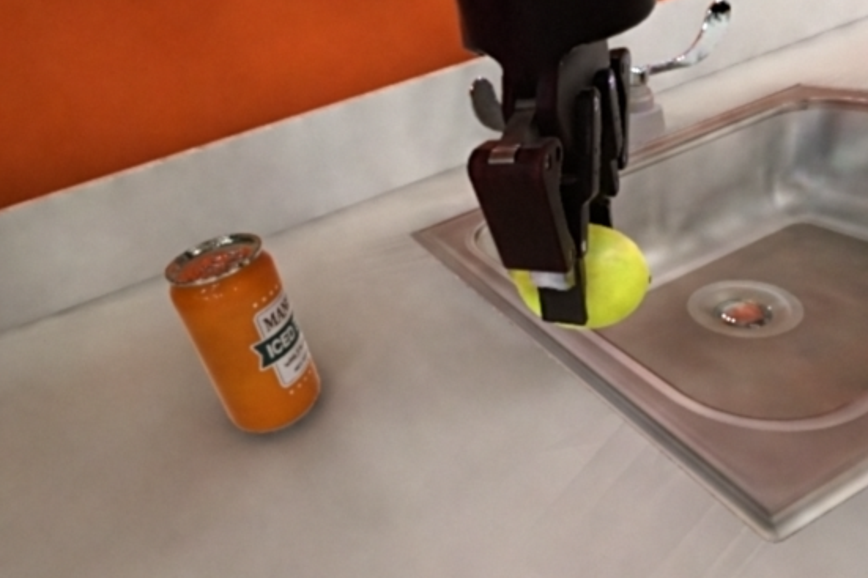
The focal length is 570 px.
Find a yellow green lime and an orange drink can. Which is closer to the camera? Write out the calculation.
Yellow green lime: pixel (624, 290), depth ~ 25.8 cm
Orange drink can: pixel (237, 296), depth ~ 28.5 cm
Depths: 25.8 < 28.5
Closer: yellow green lime
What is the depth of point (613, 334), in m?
0.512
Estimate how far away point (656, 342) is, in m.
0.492
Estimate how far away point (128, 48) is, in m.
0.506
